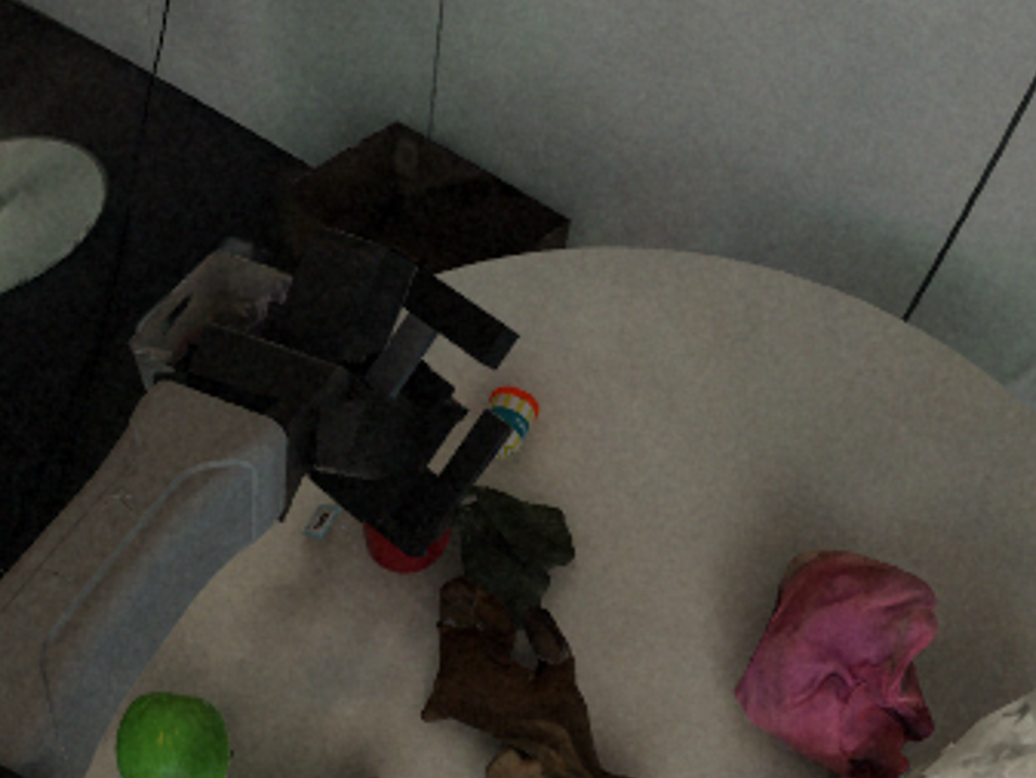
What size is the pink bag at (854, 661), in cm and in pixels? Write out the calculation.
Real size ≈ 15.8 cm
Opposite edges: (811, 762), (895, 566)
Apparent size = √((895 - 811)² + (762 - 566)²) = 213 px
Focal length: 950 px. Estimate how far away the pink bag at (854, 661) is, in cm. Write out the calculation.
Depth = focal length · real size / apparent size = 950 · 15.8 / 213 = 70.5 cm
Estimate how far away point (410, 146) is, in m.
1.889
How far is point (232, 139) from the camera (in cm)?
217.5
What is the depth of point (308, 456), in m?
0.405
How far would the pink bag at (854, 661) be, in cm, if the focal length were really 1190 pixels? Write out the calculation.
Depth = focal length · real size / apparent size = 1190 · 15.8 / 213 = 88.3 cm
